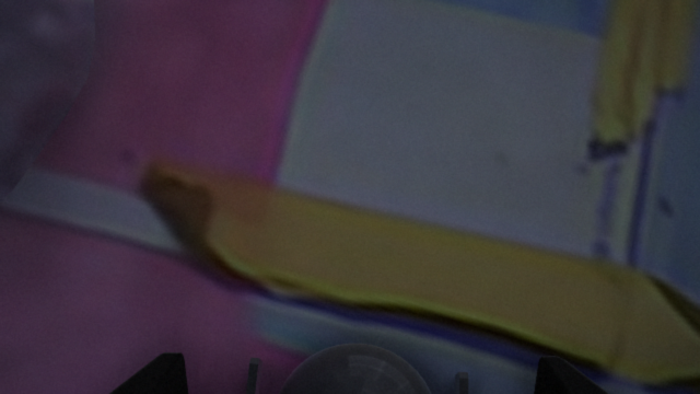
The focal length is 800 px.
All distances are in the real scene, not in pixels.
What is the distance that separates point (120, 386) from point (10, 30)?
0.157 ft

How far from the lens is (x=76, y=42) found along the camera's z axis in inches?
4.36

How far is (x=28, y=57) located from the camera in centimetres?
10.4

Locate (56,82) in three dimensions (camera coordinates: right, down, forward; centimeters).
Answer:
(-3.9, -1.5, 10.6)

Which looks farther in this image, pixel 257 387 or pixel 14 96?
pixel 257 387

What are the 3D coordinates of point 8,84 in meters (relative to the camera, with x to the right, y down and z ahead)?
(-0.042, -0.014, 0.099)

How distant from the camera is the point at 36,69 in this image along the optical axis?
0.104 metres

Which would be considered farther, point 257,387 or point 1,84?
point 257,387

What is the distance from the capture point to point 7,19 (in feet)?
0.340

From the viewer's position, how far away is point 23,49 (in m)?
0.104

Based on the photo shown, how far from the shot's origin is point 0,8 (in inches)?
4.06

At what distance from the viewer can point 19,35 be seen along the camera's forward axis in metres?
0.105

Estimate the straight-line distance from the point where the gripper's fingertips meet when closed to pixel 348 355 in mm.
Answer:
6

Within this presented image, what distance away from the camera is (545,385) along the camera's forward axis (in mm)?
108

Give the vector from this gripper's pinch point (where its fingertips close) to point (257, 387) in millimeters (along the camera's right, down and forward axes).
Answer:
(-15, 1, 4)

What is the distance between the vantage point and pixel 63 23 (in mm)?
110

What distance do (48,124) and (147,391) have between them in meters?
0.035

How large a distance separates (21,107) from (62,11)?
0.019 metres

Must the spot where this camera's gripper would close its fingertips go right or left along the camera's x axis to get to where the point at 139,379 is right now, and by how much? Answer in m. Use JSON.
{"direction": "left", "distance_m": 0.028}

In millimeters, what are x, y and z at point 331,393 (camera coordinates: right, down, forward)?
(-2, 26, 107)

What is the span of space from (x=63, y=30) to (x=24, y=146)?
0.072ft
